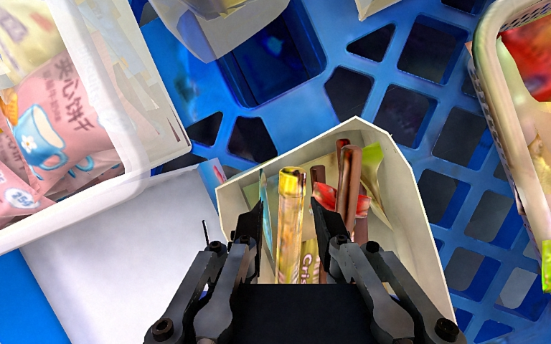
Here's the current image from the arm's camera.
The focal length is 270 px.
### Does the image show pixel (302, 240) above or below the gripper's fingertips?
below

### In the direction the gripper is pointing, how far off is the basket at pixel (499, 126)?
3.3 cm

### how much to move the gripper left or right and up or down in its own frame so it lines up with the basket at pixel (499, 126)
16.0 cm to the right, 4.4 cm up

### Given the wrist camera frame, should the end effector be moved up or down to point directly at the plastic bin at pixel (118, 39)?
up

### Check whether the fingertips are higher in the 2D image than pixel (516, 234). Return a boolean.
true

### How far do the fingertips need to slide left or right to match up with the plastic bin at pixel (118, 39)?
12.5 cm to the left

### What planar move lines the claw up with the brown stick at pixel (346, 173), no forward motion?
4.9 cm to the right, 0.6 cm up

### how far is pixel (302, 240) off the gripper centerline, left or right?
2.0 cm to the right

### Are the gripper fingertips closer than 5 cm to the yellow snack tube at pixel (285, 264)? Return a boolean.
false

